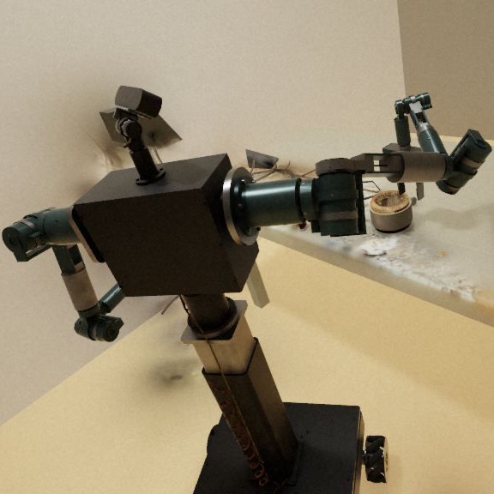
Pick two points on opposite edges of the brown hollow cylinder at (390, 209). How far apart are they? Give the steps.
Actual span ≈ 15.6 cm
Opposite edges: (388, 190), (393, 233)
Span in pixels = √((393 − 388)² + (233 − 190)²) = 43 px
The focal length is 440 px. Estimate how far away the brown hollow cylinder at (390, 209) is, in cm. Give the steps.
Distance = focal length × actual span ÷ span in pixels = 440 × 15.6 ÷ 43 = 159.6 cm
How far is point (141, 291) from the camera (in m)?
1.051
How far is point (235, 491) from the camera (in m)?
1.481
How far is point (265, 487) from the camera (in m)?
1.467
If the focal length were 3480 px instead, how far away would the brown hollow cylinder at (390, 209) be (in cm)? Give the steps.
Distance = focal length × actual span ÷ span in pixels = 3480 × 15.6 ÷ 43 = 1262.5 cm
